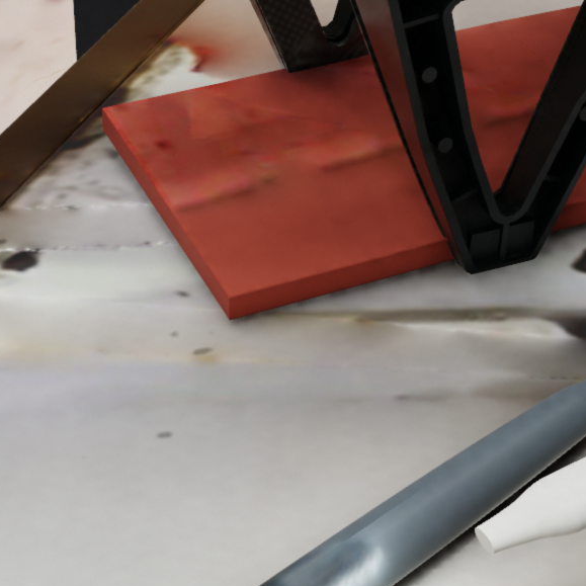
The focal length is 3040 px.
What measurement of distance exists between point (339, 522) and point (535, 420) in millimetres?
33

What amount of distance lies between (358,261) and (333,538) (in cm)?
8.6

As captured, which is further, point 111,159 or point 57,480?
point 111,159

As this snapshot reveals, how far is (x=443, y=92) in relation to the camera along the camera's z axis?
0.486m

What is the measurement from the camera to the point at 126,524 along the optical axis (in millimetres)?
449

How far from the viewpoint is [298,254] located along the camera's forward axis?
0.505 metres

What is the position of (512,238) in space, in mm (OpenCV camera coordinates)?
(37, -9, 510)

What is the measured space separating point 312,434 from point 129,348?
0.039 metres

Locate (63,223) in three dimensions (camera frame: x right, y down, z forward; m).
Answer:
(-0.040, -0.012, 0.527)

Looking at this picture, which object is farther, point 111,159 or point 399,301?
point 111,159

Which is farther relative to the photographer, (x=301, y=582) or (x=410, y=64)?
(x=410, y=64)

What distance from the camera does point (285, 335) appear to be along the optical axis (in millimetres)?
494

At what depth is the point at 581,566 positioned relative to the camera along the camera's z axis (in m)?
0.438

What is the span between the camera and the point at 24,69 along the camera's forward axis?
2.233 meters

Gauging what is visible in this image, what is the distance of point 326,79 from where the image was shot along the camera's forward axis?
0.554m

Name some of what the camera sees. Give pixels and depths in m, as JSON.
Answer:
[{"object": "red slab", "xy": [265, 216], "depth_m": 0.515}]

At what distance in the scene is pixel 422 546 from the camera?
431 mm

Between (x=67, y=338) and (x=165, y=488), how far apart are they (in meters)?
0.047
